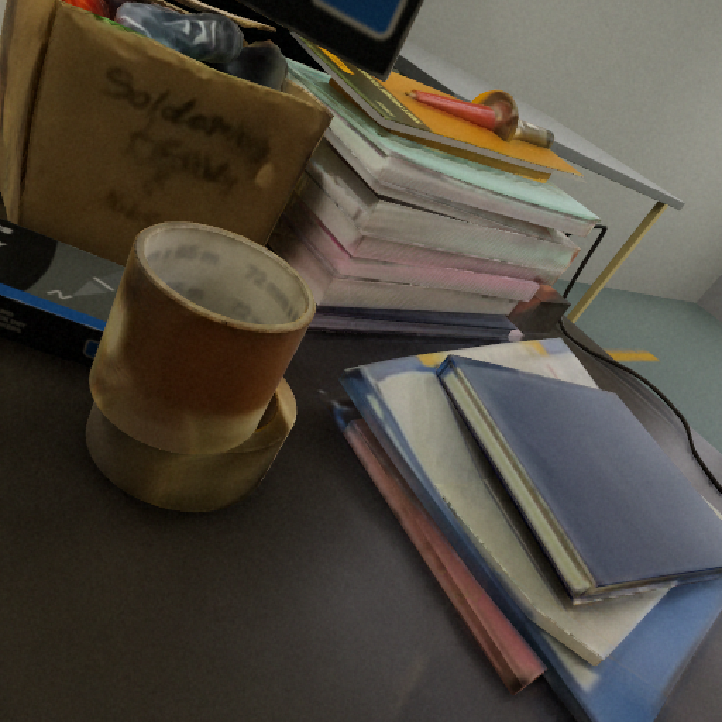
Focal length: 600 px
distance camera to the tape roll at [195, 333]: 24.1 centimetres
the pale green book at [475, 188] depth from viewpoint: 49.9 centimetres
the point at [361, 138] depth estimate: 44.3 centimetres
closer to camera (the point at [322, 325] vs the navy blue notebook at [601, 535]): the navy blue notebook at [601, 535]
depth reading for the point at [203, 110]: 38.9 centimetres
